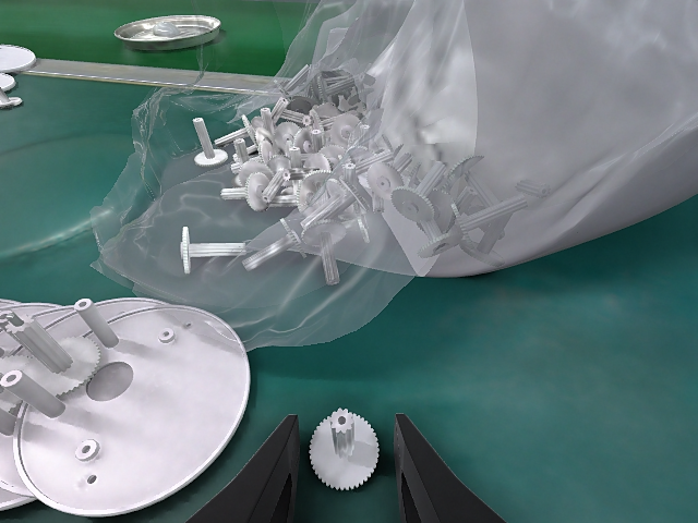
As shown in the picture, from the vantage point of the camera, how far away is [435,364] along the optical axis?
122 millimetres

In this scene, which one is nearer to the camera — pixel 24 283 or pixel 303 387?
pixel 303 387

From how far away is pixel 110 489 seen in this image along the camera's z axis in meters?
0.09

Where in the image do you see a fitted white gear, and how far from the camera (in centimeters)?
(53, 365), 10.3 centimeters

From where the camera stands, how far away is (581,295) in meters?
0.14

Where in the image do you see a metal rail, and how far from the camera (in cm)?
(121, 72), 34.0 cm

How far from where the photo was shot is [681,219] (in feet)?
0.58

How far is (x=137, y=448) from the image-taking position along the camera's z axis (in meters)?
0.10

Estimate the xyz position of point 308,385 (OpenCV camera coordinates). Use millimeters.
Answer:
(-14, 43, 117)

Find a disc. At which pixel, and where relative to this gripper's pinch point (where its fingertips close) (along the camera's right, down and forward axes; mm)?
(13,56), offset (-358, -271, 256)

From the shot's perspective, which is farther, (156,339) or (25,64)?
(25,64)

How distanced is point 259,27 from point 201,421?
1.809 feet

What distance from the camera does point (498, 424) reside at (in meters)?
0.11

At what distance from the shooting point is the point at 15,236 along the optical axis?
173mm

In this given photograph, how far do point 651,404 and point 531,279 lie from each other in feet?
0.19

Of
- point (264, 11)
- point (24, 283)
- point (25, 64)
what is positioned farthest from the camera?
point (264, 11)

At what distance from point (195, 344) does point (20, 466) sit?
2.05 inches

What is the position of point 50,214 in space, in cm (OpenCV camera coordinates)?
(-16.6, -2.6, 18.6)

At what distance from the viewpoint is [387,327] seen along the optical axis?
0.436ft

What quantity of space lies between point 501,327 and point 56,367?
0.505ft

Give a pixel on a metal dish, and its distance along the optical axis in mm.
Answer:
(165, 33), 448 mm
